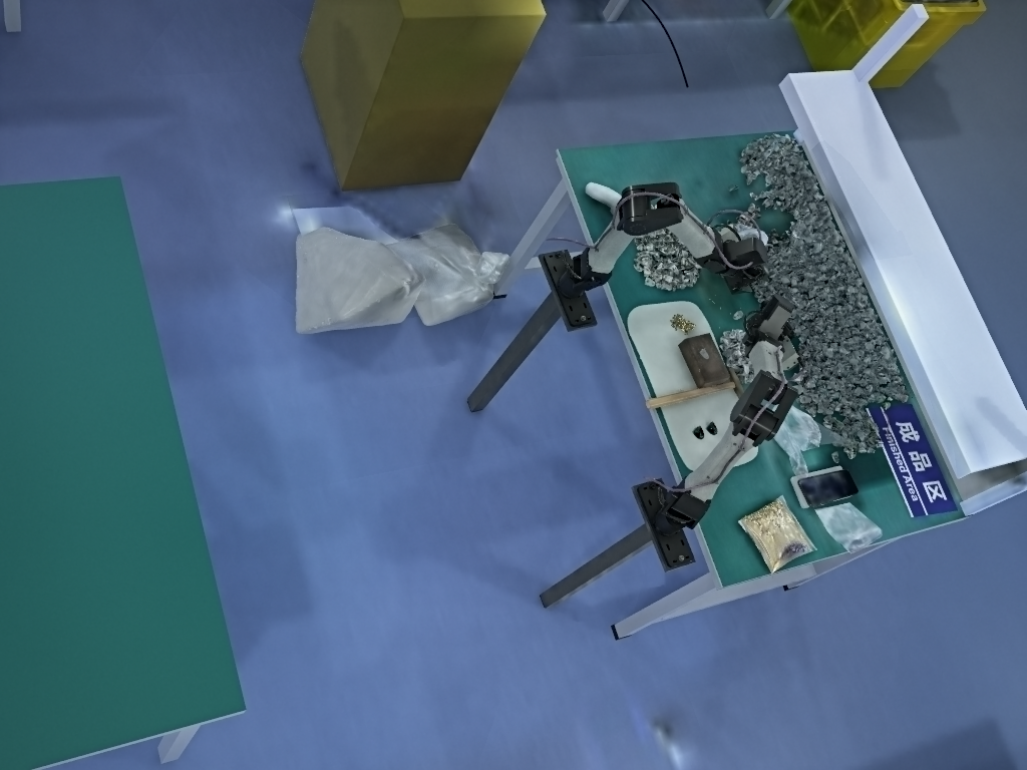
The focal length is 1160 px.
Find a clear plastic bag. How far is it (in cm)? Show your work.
Location: (858, 526)
Edge pixels: (830, 506), (868, 544)
Apparent size = sqrt((868 - 830)^2 + (544 - 506)^2) = 54 px
True size: about 12.5 cm
Depth = focal length * true size / apparent size = 1160 * 12.5 / 54 = 268.5 cm
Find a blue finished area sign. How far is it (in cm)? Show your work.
Location: (931, 484)
Edge pixels: (889, 407), (934, 514)
Apparent size = sqrt((934 - 889)^2 + (514 - 407)^2) = 116 px
True size: about 29.9 cm
Depth = focal length * true size / apparent size = 1160 * 29.9 / 116 = 299.0 cm
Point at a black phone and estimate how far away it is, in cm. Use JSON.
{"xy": [817, 488], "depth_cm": 284.5}
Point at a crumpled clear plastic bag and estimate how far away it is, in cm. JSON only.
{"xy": [800, 426], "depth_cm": 292.0}
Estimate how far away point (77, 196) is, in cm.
252.7
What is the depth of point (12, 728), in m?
2.068
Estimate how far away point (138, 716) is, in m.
2.145
